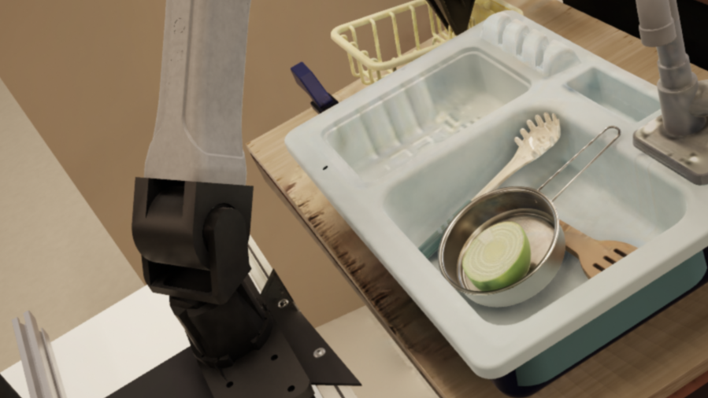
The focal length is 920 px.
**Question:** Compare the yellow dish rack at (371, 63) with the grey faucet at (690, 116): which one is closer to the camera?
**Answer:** The grey faucet

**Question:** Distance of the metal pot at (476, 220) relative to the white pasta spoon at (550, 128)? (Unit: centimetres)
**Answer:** 10.8 centimetres

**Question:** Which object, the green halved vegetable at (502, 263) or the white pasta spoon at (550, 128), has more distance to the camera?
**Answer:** The white pasta spoon

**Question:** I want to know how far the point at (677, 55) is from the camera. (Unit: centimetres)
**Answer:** 64.1 centimetres

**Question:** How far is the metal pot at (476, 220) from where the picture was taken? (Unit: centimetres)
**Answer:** 75.0 centimetres

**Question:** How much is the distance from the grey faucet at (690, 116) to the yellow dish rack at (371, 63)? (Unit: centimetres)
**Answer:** 37.6 centimetres

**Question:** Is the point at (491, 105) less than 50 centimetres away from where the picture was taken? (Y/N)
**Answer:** N

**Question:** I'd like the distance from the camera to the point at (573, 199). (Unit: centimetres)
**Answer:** 76.5 centimetres

